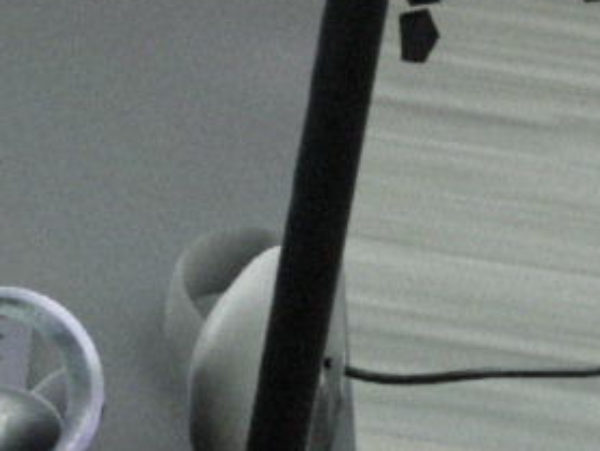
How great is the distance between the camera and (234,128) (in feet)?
8.724

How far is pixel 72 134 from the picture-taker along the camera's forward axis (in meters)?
2.607

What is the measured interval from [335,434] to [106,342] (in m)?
0.130

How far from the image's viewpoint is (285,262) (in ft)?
6.829

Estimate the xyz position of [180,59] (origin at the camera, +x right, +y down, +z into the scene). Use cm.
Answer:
(-6.7, -9.3, 274.9)

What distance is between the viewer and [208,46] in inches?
109.38

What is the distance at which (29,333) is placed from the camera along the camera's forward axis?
2.312 meters

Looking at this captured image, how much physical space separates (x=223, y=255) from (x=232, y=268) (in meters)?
0.010

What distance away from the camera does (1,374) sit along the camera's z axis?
7.418ft

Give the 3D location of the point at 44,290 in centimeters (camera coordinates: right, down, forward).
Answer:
(-12.5, 3.2, 239.7)

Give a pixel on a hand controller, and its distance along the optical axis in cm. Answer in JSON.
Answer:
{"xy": [5, 447], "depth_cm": 206.9}

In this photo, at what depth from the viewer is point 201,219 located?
2.524 metres

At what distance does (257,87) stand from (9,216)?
0.938 ft

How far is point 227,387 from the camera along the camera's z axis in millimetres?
2133
